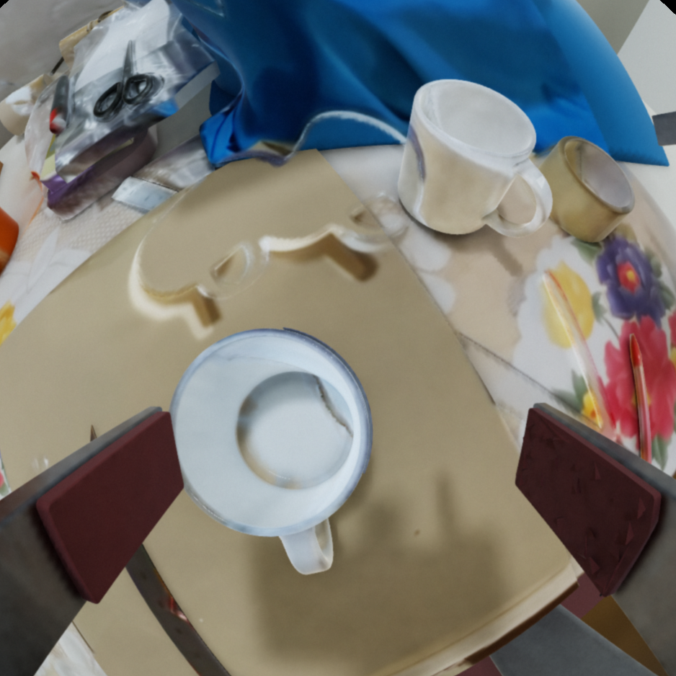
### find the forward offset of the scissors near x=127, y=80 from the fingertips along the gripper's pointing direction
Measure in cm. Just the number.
16.8

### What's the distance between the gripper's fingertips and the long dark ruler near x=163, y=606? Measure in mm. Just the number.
241

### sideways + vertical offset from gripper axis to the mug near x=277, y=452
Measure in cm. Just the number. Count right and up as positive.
(-4.2, -6.1)

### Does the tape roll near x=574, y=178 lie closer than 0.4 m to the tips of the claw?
Yep.

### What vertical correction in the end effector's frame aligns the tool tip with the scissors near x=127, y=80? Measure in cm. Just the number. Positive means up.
25.4

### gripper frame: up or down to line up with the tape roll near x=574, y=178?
up

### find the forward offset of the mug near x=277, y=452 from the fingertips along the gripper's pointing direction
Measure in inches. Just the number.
4.8

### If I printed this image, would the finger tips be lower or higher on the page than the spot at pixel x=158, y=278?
Lower.

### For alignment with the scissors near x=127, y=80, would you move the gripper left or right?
left

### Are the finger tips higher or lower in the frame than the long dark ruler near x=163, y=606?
Higher.

